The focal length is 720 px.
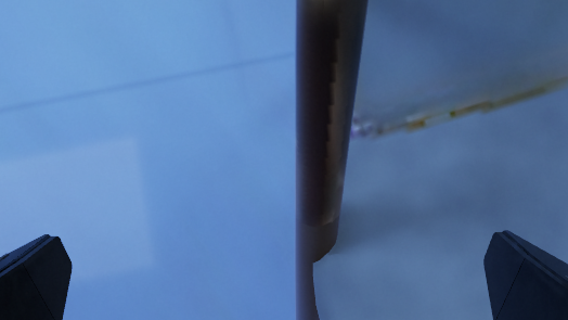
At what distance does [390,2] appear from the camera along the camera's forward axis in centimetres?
49.7

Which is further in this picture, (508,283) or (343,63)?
(343,63)

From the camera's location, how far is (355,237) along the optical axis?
0.46m

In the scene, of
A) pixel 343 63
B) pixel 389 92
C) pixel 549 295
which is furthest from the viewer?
pixel 389 92

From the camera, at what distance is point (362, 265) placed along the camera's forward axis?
45.5 centimetres

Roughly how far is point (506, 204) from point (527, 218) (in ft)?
0.05

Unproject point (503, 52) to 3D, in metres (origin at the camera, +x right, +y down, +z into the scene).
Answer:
(0.147, -0.072, 0.481)

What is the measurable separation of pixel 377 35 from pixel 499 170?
0.404 ft

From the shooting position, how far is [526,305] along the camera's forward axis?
125 mm

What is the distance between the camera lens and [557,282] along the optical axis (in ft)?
0.36

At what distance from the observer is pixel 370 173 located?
46.8 centimetres

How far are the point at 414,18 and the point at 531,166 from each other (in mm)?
127

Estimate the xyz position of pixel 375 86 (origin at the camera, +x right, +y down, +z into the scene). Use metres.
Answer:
(0.062, -0.050, 0.484)

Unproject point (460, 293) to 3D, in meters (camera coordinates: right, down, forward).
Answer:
(0.110, 0.083, 0.446)

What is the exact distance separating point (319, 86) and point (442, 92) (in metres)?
0.18

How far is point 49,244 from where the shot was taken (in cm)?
14.0

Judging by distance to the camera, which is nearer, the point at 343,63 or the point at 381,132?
the point at 343,63

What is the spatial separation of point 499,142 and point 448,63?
6.3cm

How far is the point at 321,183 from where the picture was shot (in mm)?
388

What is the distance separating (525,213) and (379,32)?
15.5cm

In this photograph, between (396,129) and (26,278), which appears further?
(396,129)

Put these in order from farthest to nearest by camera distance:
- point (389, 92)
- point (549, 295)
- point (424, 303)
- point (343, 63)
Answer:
point (389, 92)
point (424, 303)
point (343, 63)
point (549, 295)

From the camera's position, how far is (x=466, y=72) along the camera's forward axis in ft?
1.57
